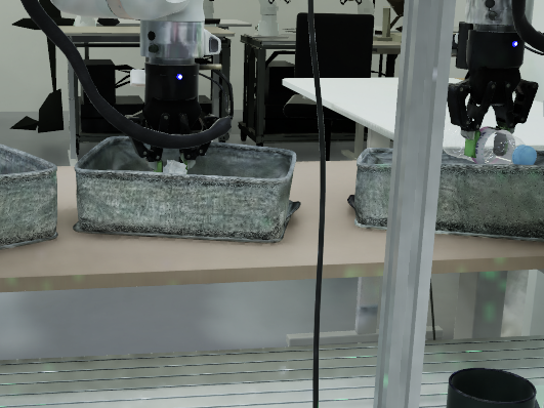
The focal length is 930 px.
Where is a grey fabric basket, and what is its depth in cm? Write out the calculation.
Location: (124, 188)
Opposite edges: (75, 183), (289, 195)
Size in pixels = √((289 - 75)² + (195 - 183)²) = 214 px
True size ≈ 27.6 cm
Distance from the camera = focal length · true size / size in pixels = 930 · 27.6 / 214 = 119.9 cm
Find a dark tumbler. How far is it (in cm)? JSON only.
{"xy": [501, 397], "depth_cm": 92.6}
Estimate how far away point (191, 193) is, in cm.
118.8
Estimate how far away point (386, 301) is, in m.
0.564
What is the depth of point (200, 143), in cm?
127.8
